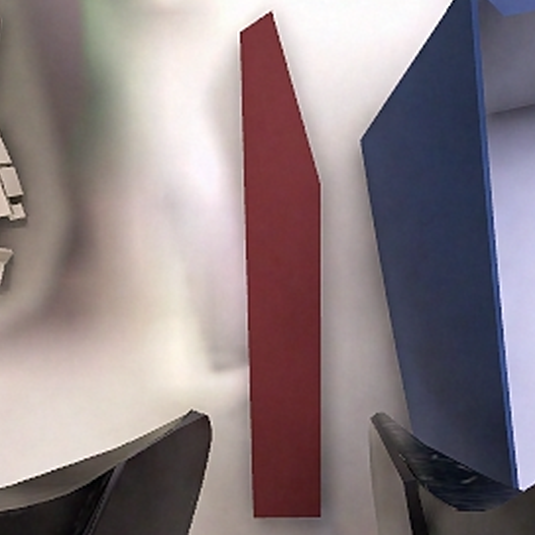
**Please tell me how long the long dark red plate located at (266, 89) is. Say it as you would aloud.**
one hundred eighty-four millimetres

**Before I do anything, I need to know how wide the long dark red plate located at (266, 89) is. Say it as you would aloud.**
twenty-eight millimetres

